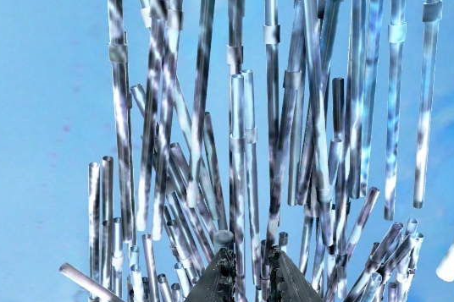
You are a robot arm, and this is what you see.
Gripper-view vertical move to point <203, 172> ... Up.
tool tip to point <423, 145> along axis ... 1 cm.
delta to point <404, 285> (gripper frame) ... Right 5 cm, down 2 cm, forward 1 cm.
